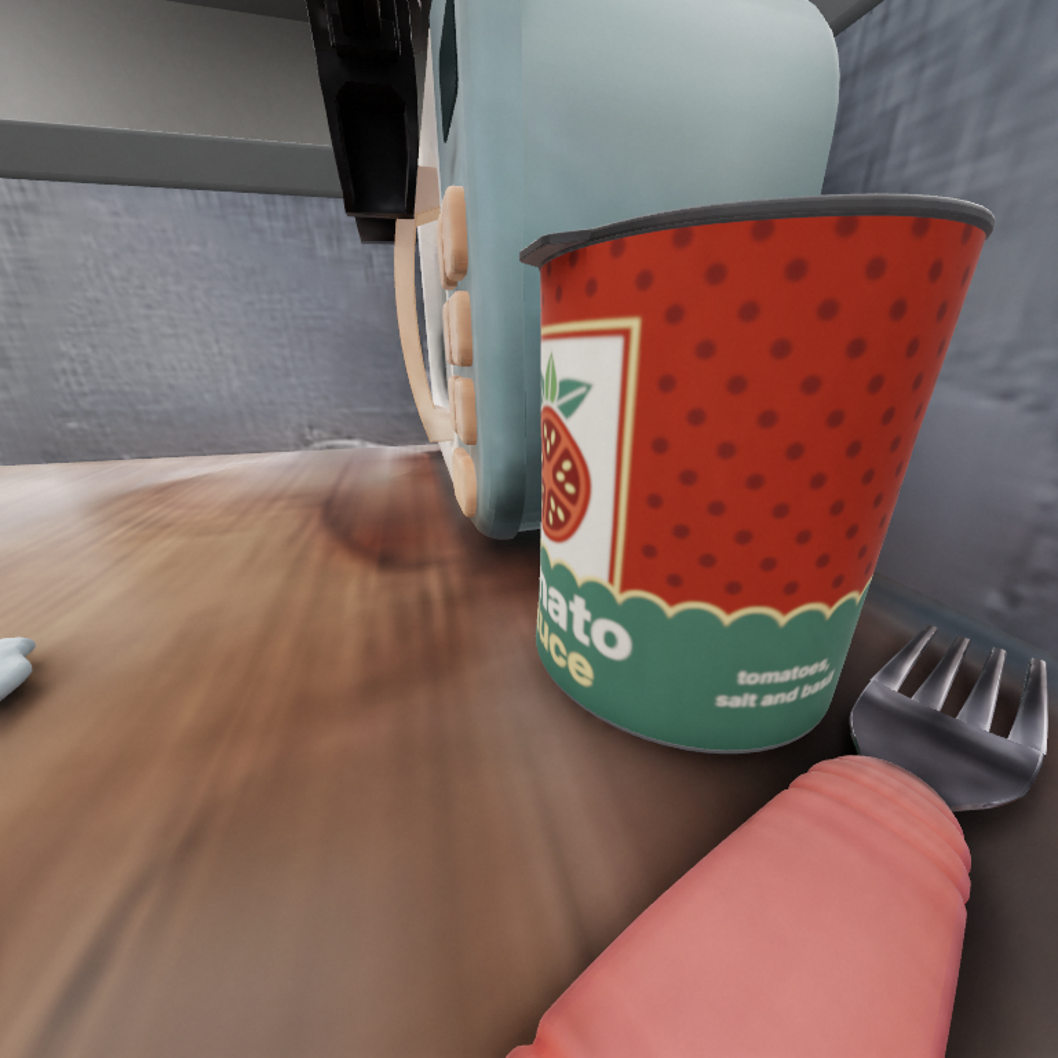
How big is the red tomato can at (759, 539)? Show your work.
True size ≈ 7.5 cm
Endpoints: (757, 752), (763, 220)
Apparent size = √((763 - 757)² + (752 - 220)²) = 532 px
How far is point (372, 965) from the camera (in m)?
0.05
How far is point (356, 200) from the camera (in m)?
0.14
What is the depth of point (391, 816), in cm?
6.3
